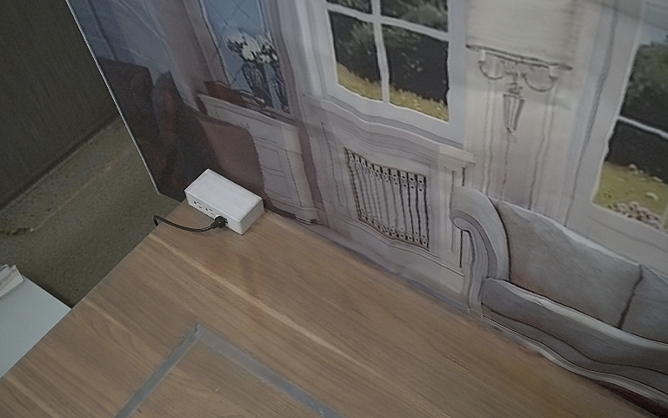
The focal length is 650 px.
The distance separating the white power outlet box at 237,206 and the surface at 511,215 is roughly 56 centimeters.
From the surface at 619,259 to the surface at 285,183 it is 60 centimeters.
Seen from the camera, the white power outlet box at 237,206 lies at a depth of 124 centimeters.
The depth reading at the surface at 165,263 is 123 centimeters.
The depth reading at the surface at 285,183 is 118 centimeters.
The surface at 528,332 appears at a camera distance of 106 centimeters.
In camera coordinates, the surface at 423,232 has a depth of 104 centimeters.
